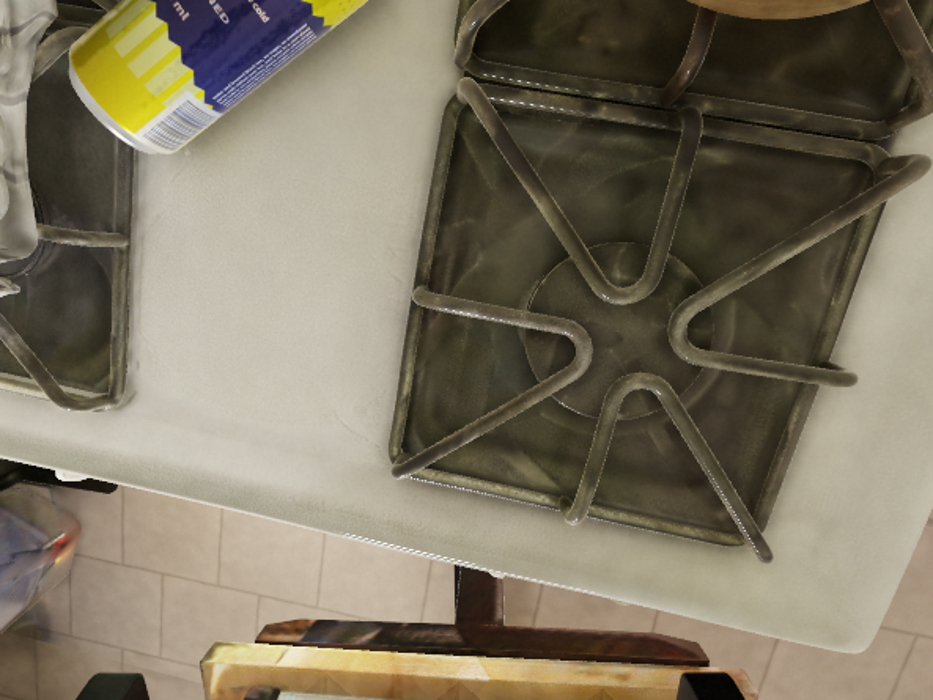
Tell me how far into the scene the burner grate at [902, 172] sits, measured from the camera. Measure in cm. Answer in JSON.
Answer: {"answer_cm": 20.4}
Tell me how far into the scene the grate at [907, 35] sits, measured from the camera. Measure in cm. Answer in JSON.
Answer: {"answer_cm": 19.4}
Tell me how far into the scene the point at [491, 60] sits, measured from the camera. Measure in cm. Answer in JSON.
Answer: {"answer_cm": 24.5}
